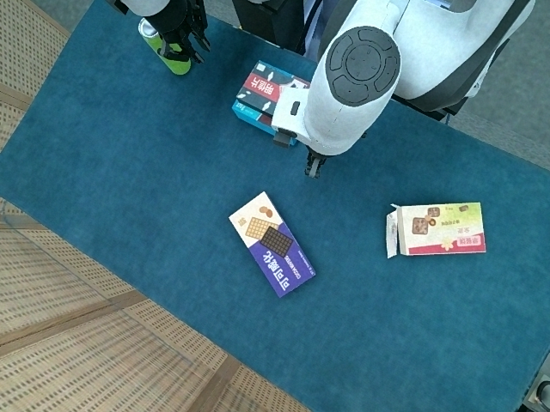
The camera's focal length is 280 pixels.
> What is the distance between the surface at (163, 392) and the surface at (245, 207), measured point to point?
~0.705 m.
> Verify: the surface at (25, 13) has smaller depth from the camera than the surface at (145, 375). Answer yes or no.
No.
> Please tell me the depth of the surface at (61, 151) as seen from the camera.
~0.772 m.
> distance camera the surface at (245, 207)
~0.638 m.
